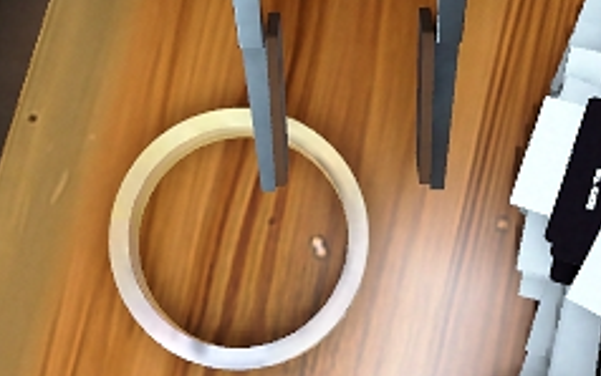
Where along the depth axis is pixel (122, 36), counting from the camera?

About 373 mm from the camera.

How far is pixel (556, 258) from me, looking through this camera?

331 mm from the camera.

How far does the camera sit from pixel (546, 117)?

It's about 339 mm away.

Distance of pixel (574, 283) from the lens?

Approximately 327 mm.

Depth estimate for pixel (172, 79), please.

It's 370 mm away.

